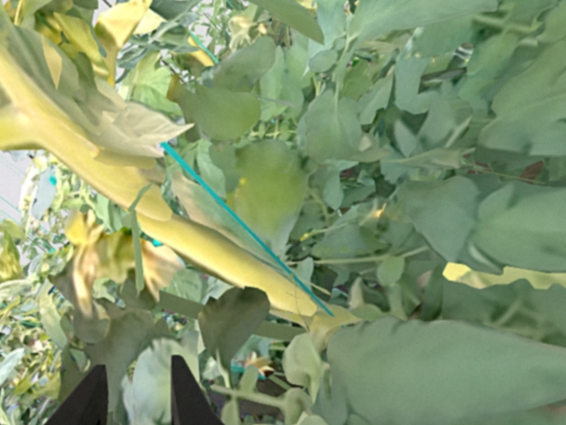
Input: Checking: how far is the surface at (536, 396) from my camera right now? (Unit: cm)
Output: 12.4 cm.
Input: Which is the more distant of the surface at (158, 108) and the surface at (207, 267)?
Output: The surface at (158, 108).
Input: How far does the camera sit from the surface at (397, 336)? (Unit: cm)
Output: 15.1 cm.
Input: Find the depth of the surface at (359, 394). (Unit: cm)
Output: 14.9 cm.
